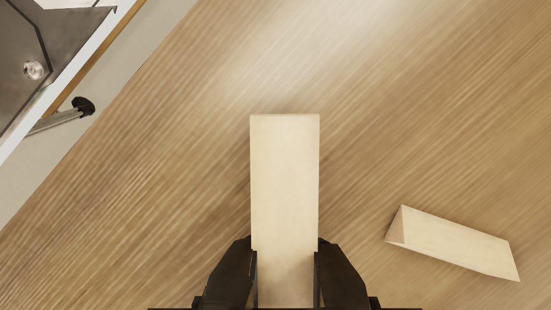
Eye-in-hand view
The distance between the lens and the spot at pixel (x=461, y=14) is 0.188 m.
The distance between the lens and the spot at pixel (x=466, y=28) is 0.190 m.
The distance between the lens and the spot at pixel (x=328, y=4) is 0.186 m.
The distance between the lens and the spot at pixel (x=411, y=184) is 0.216 m.
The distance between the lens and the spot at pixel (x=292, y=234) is 0.154 m.
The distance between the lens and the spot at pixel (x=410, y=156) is 0.210 m.
